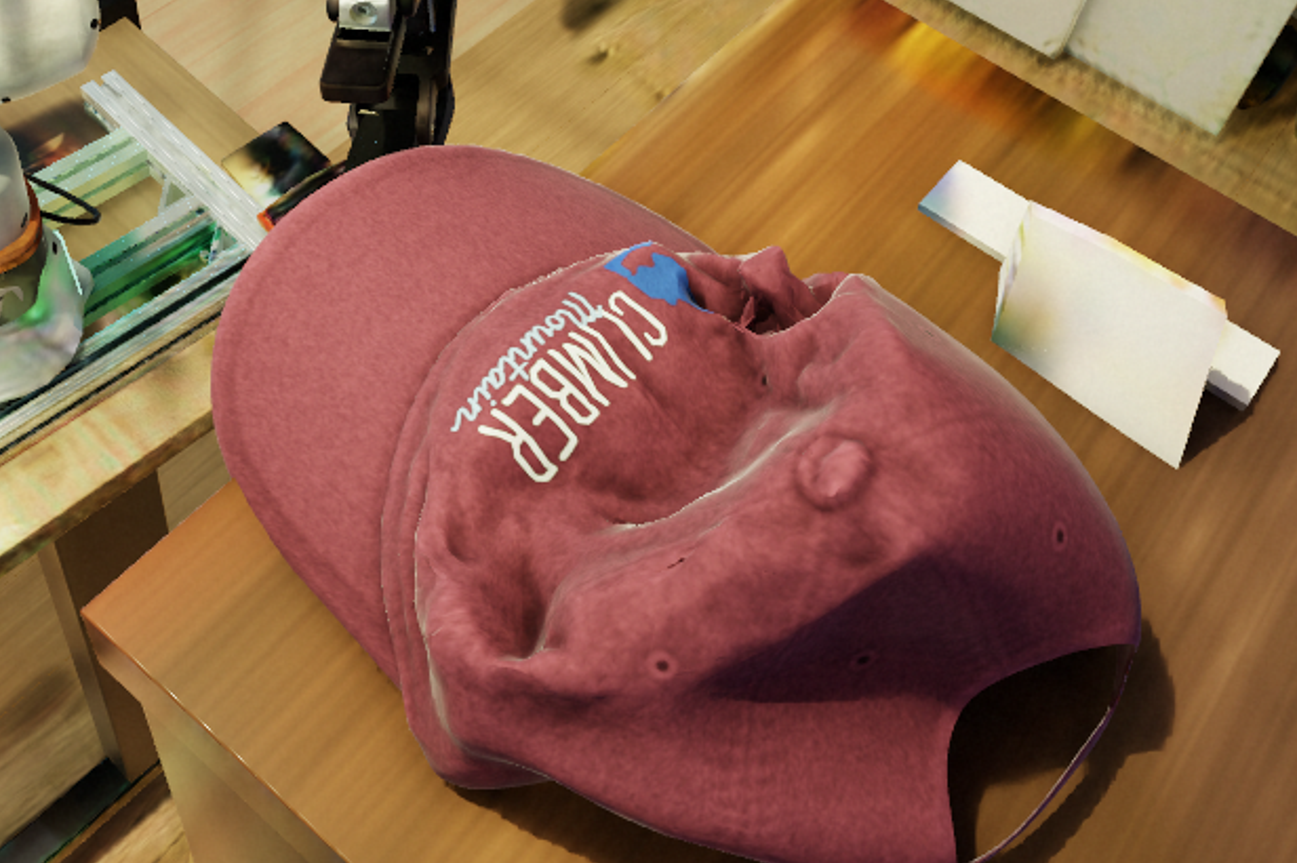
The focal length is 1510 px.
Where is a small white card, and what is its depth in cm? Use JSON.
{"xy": [1165, 325], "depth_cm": 45.8}
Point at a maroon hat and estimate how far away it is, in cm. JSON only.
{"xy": [500, 445], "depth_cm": 38.5}
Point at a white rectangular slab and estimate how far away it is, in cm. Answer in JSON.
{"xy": [961, 196], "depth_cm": 52.4}
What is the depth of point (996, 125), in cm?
55.4
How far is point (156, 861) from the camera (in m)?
1.752
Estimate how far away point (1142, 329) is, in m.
0.462
